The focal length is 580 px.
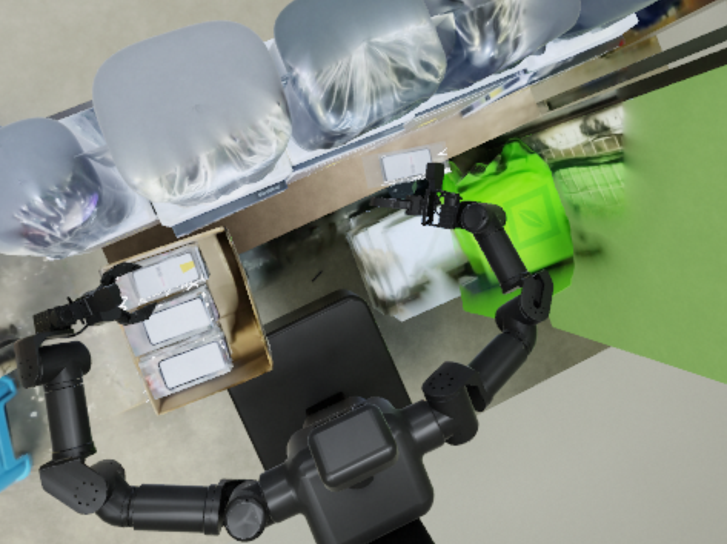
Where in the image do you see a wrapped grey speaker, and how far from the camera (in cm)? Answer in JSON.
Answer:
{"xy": [378, 26], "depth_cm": 95.7}

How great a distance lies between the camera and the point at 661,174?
1571 millimetres

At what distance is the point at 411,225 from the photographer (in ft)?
6.95

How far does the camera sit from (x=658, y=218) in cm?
166.2

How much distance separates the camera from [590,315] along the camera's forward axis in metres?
2.26

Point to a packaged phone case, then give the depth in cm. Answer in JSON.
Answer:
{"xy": [185, 366], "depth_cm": 145.7}

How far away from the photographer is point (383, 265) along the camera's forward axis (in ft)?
7.06

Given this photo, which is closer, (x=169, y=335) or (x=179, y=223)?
(x=179, y=223)

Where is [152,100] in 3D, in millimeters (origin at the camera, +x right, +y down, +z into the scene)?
(-331, -268, 874)

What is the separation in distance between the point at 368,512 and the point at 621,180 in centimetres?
119.7

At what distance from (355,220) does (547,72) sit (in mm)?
1078

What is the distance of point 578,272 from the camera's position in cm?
220.2

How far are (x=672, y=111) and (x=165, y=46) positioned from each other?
3.986ft

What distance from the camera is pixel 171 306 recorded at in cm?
144.1

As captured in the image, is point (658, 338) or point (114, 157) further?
point (658, 338)

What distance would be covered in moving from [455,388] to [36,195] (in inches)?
33.38

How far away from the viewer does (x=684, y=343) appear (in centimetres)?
180.6

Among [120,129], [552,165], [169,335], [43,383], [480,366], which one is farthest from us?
[552,165]

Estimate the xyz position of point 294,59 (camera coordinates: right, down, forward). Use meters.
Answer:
(-0.117, -0.358, 0.943)
